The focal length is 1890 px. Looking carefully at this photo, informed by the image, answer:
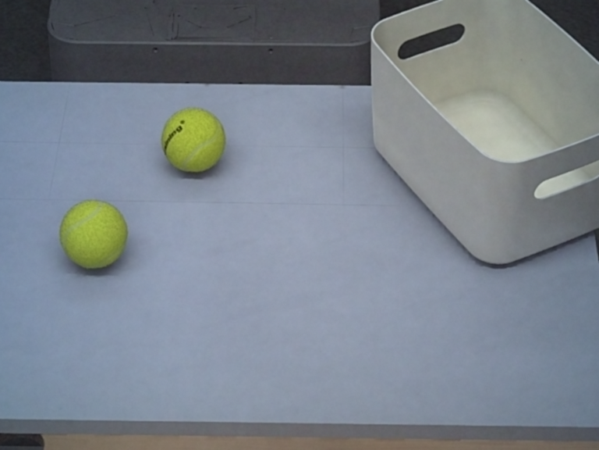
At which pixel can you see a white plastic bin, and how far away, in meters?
(535, 116), 2.011 meters

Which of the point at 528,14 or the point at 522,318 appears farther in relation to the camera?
the point at 528,14

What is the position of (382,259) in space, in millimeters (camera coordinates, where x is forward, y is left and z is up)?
(1881, -83, -35)

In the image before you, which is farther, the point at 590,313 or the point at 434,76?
the point at 434,76

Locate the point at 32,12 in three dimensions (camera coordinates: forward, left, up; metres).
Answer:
(3.261, 0.461, 0.367)

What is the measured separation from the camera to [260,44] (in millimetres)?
2795

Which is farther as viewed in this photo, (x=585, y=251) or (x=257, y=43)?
(x=257, y=43)

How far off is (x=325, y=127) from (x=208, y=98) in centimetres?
13.7

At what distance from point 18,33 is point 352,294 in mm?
1522

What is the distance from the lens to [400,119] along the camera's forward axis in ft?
6.249

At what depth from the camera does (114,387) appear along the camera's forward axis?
1748mm

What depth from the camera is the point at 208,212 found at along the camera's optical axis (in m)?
1.930

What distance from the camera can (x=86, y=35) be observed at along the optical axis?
280.5cm

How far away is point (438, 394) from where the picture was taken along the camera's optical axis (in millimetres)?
1746

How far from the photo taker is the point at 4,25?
3231mm

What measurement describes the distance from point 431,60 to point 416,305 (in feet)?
0.995

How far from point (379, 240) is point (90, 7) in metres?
1.090

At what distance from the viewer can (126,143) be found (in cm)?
201.1
